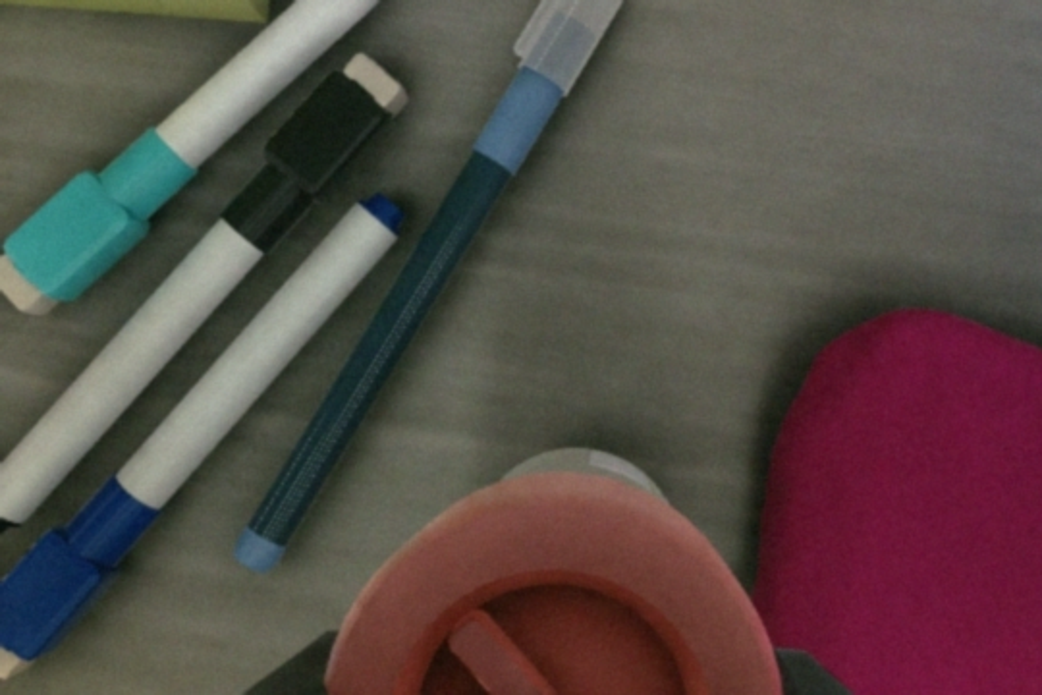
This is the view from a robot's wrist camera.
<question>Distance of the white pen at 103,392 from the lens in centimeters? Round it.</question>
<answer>The depth is 23 centimeters.</answer>
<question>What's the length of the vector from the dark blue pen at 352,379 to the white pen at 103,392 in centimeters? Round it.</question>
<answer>Close to 4 centimeters.</answer>
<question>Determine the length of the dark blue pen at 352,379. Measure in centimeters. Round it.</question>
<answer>10 centimeters end to end.</answer>
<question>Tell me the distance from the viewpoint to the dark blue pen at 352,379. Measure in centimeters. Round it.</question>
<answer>23 centimeters or so.</answer>
